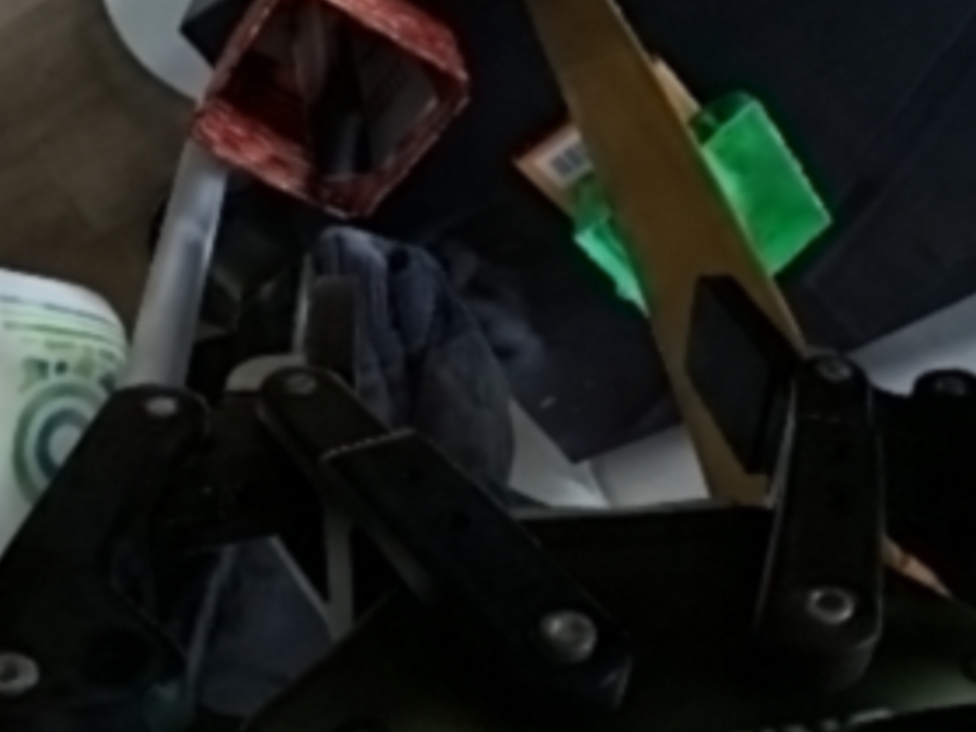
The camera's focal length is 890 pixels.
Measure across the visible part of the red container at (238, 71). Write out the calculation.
Actual size ≈ 13.4 cm
Opposite edges: (236, 31), (428, 149)
Size in the image = sqrt((428 - 236)^2 + (149 - 31)^2) = 225 px
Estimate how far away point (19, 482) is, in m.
0.426
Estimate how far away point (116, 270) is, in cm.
129.2
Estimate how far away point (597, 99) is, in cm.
39.1
